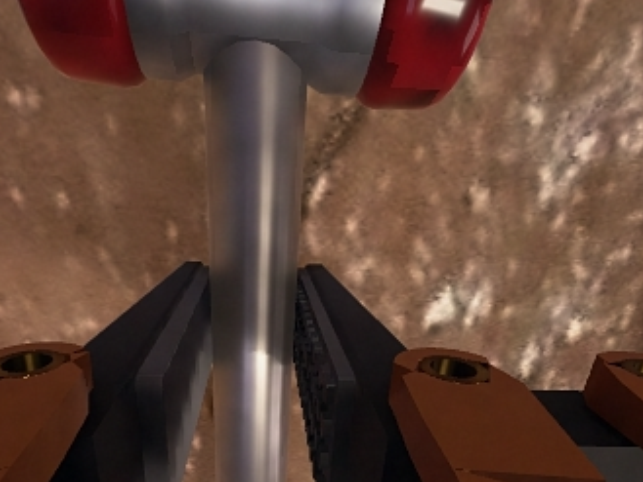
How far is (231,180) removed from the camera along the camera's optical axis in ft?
0.275

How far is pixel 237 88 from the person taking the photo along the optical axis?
81 mm

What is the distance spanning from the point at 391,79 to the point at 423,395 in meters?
0.062

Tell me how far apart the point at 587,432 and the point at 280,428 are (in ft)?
0.234

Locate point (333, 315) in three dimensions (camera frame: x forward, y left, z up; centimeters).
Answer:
(6.9, -0.1, -1.3)

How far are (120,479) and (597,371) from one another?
0.048 m

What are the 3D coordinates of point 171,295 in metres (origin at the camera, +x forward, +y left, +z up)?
(0.074, 0.027, -0.010)

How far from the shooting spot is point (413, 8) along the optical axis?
77 mm

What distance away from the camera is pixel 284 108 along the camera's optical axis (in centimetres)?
8.4

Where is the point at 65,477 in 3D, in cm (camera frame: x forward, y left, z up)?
(3.0, 2.1, -1.9)

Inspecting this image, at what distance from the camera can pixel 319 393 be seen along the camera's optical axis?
0.189ft

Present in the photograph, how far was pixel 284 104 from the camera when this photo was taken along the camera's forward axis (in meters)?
0.084

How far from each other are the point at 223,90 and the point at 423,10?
1.27 inches

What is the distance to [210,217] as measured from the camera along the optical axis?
0.291ft

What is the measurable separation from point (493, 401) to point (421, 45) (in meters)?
0.061

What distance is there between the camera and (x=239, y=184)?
83 mm

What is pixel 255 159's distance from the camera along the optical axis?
8.3 centimetres
